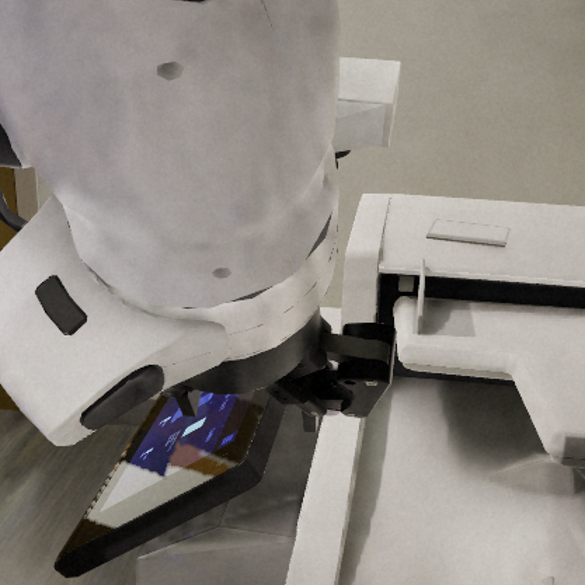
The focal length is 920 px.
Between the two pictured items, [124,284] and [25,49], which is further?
[124,284]

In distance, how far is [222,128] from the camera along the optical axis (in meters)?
0.205

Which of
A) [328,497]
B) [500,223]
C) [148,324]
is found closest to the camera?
[148,324]

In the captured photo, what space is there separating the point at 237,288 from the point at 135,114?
0.086 meters

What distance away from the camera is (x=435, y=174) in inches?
95.49

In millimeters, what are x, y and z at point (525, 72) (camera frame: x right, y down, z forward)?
(581, -548, 2309)

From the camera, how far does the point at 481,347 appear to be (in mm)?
633

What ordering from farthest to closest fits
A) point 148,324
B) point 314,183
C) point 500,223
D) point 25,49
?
point 500,223 > point 148,324 > point 314,183 > point 25,49

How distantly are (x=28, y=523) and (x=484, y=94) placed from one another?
1584 millimetres

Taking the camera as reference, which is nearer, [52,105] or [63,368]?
[52,105]

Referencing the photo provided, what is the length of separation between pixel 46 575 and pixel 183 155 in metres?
2.103

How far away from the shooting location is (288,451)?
0.748 metres

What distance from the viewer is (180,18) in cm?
18.0

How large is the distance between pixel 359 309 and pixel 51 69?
22.83 inches

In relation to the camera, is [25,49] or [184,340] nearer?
[25,49]

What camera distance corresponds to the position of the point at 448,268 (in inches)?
29.14

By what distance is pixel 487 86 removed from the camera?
2.333 meters

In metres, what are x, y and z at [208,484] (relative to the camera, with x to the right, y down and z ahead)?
(-0.057, 0.130, 0.614)

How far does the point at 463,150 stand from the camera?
7.856ft

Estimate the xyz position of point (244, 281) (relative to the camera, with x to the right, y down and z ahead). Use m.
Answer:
(-0.014, -0.003, 0.271)

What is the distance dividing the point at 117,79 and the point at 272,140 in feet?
0.146

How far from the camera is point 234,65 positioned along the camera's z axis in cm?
19.2

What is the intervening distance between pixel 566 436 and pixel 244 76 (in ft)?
1.119
